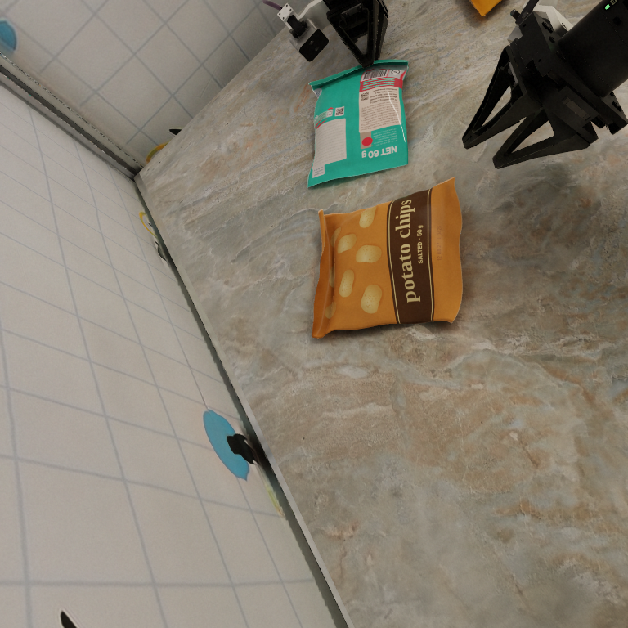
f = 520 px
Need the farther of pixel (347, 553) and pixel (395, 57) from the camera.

Pixel (395, 57).

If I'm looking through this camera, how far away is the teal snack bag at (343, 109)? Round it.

67 cm.

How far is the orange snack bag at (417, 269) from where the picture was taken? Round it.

52 cm.

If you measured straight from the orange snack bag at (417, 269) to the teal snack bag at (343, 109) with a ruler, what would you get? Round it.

27 cm.

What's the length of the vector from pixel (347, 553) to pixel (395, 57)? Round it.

62 cm.

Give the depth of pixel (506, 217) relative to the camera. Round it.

53 cm.

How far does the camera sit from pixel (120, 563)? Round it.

34 cm.

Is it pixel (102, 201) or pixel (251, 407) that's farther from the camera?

Pixel (102, 201).

